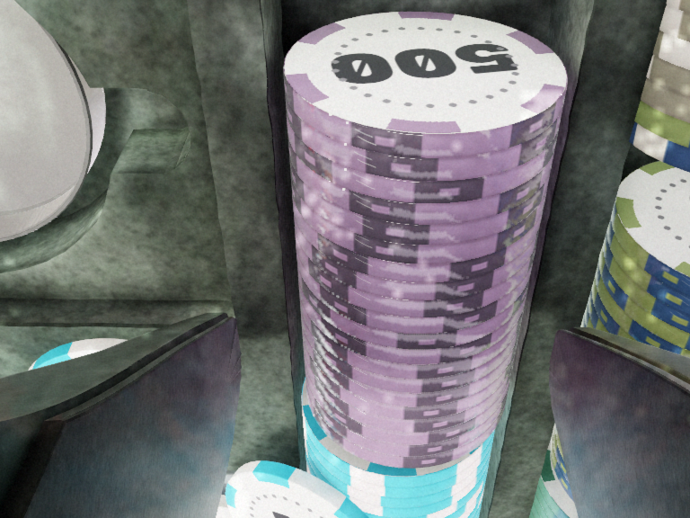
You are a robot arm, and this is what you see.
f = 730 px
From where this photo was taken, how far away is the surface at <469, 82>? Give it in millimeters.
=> 96 millimeters.
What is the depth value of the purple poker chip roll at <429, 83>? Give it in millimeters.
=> 96 millimeters.
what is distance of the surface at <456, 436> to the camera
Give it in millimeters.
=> 124 millimeters.
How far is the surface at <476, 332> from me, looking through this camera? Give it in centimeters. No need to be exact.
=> 11 centimeters.
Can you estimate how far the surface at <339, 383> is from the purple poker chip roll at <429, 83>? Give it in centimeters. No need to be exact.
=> 5 centimeters.
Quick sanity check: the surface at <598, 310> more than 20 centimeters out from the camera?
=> Nope.
